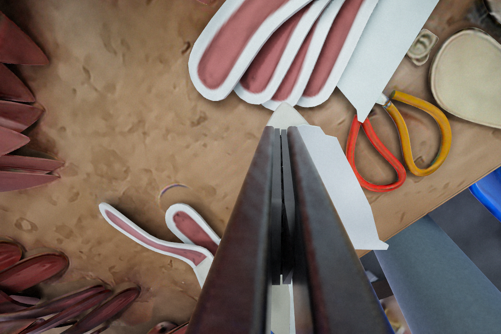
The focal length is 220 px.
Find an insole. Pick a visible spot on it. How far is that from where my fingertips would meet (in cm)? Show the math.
Where the fingertips would meet: at (280, 156), depth ≈ 9.2 cm
Insole: at (241, 41), depth ≈ 19.5 cm
Ahead = object depth − fingertip depth = 19.5 − 9.2 = 10.3 cm
Right of the fingertips ≈ -3.2 cm
Down from the fingertips ≈ -10.4 cm
Straight-line distance = √(ahead² + right² + down²) = √(10.3² + (-3.2)² + (-10.4)²) = 15.0 cm
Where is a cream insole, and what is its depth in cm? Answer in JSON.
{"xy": [491, 83], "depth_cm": 21.8}
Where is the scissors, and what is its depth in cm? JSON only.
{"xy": [389, 109], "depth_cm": 23.1}
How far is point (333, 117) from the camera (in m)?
0.25
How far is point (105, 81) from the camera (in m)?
0.24
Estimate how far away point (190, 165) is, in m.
0.28
